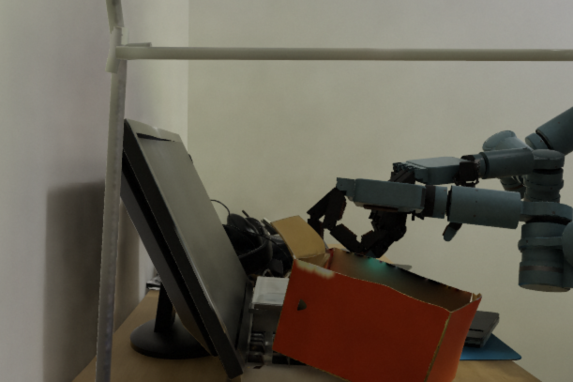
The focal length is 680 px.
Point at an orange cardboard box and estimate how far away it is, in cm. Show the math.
Position in the image: (354, 339)
Endpoints: (288, 283), (460, 357)
Size in the image = √((460 − 288)² + (357 − 283)²) = 187 px
True size ≈ 19.3 cm
Distance from the camera = focal length × true size / size in the image = 680 × 19.3 / 187 = 70.2 cm
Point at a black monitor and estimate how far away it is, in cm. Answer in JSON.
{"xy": [219, 298], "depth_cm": 76.9}
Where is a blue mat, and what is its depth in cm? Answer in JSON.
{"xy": [491, 347], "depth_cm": 88.3}
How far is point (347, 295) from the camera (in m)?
0.69
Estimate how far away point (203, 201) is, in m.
1.03
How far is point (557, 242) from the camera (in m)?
0.82
